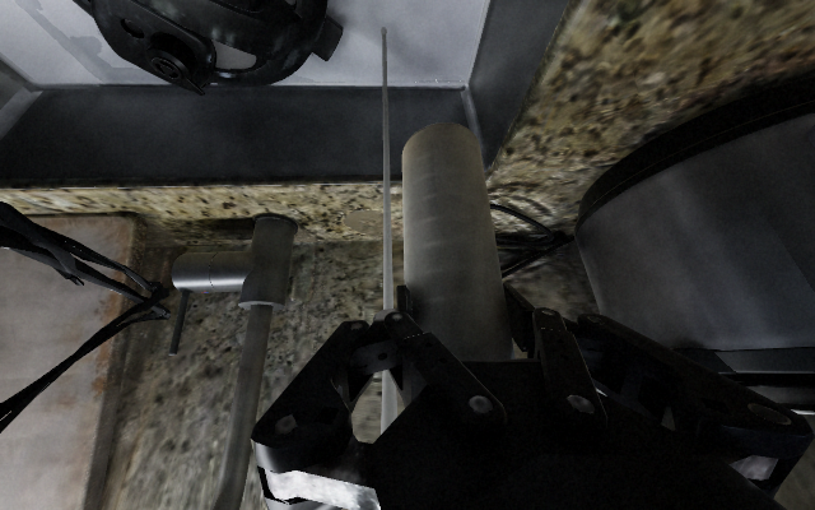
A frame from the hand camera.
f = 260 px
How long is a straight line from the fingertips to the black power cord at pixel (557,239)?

I'd put it at 0.282 meters.

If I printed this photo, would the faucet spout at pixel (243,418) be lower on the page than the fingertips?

Yes.

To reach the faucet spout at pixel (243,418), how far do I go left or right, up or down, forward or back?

Approximately 0.177 meters left, 0.138 meters down and 0.039 meters forward.

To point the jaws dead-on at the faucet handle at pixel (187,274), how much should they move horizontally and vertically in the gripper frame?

The alignment correction needed for the faucet handle at pixel (187,274) in gripper coordinates is 0.261 meters left and 0.026 meters down.

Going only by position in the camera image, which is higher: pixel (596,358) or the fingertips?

In the camera image, the fingertips appear higher than pixel (596,358).

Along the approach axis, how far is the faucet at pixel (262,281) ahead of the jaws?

Estimated 0.112 meters.

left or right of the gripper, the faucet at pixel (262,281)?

Left, judging by the image.

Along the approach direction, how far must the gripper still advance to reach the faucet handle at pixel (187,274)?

About 0.117 meters, forward only.

